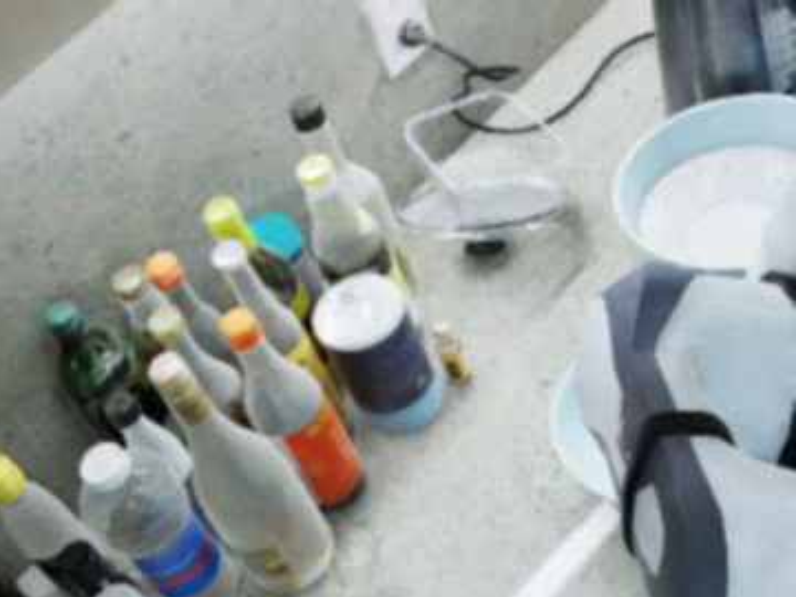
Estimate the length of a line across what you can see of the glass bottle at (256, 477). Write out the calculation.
Physical span ≈ 8.2 cm
Edge pixels: (205, 514), (285, 458)
Span in the image = √((285 − 205)² + (514 − 458)²) = 98 px
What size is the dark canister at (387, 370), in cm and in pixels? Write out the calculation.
Physical span ≈ 16.0 cm
Edge pixels: (342, 281), (416, 428)
Span in the image = √((416 − 342)² + (428 − 281)²) = 165 px
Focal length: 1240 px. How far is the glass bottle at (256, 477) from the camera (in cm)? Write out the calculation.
Distance from the camera = focal length × physical span ÷ span in the image = 1240 × 8.2 ÷ 98 = 103.8 cm
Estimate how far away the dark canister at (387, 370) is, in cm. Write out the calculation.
Distance from the camera = focal length × physical span ÷ span in the image = 1240 × 16.0 ÷ 165 = 120.2 cm
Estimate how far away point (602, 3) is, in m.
1.480
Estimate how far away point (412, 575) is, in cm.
108.7
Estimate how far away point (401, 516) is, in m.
1.131
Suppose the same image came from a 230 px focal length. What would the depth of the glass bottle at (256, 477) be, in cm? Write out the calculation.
Distance from the camera = focal length × physical span ÷ span in the image = 230 × 8.2 ÷ 98 = 19.2 cm
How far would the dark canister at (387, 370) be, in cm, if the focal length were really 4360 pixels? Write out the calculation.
Distance from the camera = focal length × physical span ÷ span in the image = 4360 × 16.0 ÷ 165 = 422.8 cm
